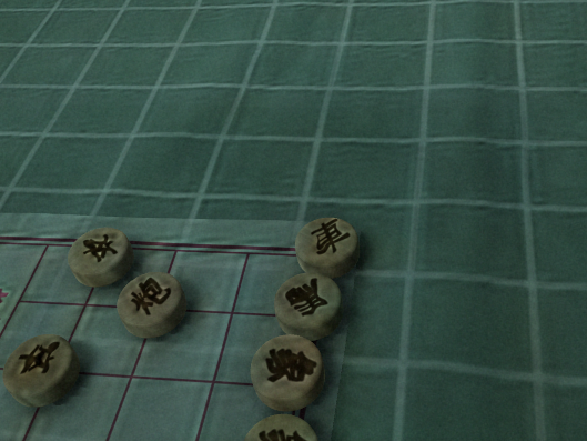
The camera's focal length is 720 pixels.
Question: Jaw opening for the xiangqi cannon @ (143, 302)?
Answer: About 25 mm.

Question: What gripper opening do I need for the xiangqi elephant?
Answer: About 24 mm.

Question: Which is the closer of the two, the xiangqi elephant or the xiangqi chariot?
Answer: The xiangqi elephant.

